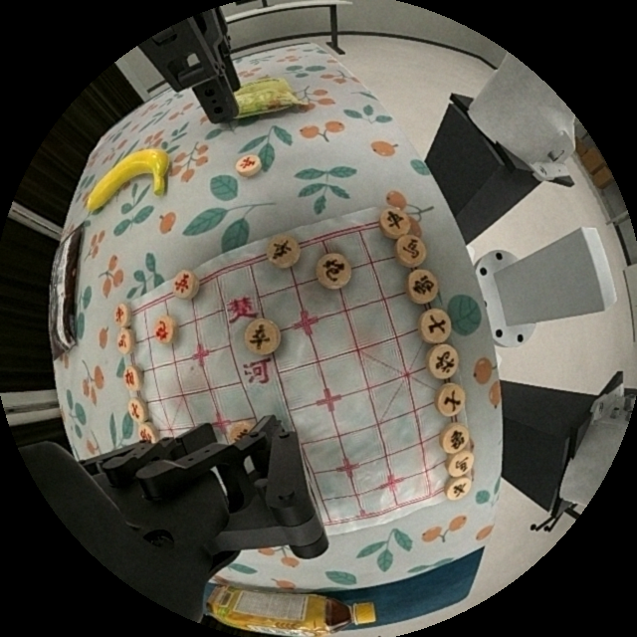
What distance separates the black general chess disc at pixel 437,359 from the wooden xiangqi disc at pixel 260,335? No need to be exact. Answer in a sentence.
The 3D distance between the black general chess disc at pixel 437,359 and the wooden xiangqi disc at pixel 260,335 comes to 12 centimeters.
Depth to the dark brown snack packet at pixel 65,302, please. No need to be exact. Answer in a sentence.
The estimated depth of the dark brown snack packet at pixel 65,302 from the camera is 17 centimeters.
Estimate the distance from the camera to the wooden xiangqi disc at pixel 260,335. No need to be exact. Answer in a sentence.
The wooden xiangqi disc at pixel 260,335 has a depth from the camera of 15 centimeters.
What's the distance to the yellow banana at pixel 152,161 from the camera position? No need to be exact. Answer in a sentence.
The distance from the camera to the yellow banana at pixel 152,161 is 17 centimeters.
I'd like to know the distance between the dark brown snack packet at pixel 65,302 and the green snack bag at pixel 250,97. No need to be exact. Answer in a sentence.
distance from the dark brown snack packet at pixel 65,302 to the green snack bag at pixel 250,97 is roughly 37 centimeters
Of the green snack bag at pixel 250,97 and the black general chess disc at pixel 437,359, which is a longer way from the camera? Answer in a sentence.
Between the black general chess disc at pixel 437,359 and the green snack bag at pixel 250,97, the one that lies farther from the camera is the green snack bag.
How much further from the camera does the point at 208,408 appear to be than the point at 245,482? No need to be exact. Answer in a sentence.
The camera's distance to the point at 208,408 is greater than its distance to the point at 245,482 by 8 centimeters.
